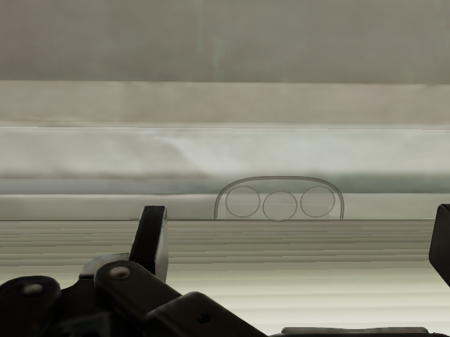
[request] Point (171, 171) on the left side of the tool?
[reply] yep
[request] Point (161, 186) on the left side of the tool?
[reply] yep
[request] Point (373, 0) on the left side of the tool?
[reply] nope
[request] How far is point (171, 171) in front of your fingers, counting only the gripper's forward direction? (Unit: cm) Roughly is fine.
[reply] 5 centimeters
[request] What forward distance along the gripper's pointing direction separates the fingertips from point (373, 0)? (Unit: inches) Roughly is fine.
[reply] 7 inches
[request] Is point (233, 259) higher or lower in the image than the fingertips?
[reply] lower
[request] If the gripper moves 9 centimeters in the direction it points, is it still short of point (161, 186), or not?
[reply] nope
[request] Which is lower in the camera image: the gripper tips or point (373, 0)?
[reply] the gripper tips
